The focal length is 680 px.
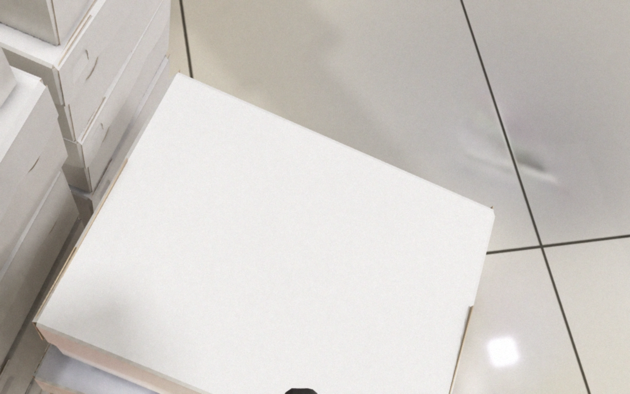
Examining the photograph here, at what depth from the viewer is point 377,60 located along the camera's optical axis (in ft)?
2.988

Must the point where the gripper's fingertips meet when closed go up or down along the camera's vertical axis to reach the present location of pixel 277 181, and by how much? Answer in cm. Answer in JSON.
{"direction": "up", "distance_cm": 4.1}

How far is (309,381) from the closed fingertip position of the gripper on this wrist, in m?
0.124

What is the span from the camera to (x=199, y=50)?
85.4 cm

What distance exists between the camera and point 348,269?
0.823 feet

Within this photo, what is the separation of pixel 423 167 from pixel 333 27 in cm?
22.9

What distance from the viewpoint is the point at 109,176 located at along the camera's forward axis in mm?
404

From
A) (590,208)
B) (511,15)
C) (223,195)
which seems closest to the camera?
(223,195)

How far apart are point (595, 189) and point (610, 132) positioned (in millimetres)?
100

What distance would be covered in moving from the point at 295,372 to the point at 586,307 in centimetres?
69.3

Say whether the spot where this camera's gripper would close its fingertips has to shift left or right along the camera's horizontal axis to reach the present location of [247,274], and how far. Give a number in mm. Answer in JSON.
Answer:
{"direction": "left", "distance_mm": 22}

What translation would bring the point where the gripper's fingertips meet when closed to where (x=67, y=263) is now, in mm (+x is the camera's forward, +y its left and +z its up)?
(120, 81, 13)

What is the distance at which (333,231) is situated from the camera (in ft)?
0.838

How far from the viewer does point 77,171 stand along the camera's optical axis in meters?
0.360

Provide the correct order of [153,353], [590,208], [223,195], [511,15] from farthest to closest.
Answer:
[511,15]
[590,208]
[223,195]
[153,353]

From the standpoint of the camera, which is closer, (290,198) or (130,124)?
(290,198)

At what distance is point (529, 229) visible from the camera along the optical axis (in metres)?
0.858

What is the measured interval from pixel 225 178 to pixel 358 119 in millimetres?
625

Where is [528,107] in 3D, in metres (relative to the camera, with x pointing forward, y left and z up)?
(0.938, -0.293, 0.123)

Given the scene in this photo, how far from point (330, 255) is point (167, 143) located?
74 mm

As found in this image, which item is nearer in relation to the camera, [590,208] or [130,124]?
[130,124]

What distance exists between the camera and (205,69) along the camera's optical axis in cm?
84.5

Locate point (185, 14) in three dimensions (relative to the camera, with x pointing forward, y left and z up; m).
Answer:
(0.871, 0.165, 0.233)

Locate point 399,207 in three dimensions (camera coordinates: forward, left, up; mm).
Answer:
(266, -33, -4)

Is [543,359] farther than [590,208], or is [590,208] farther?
[590,208]

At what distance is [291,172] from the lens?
262mm

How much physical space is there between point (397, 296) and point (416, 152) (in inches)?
24.79
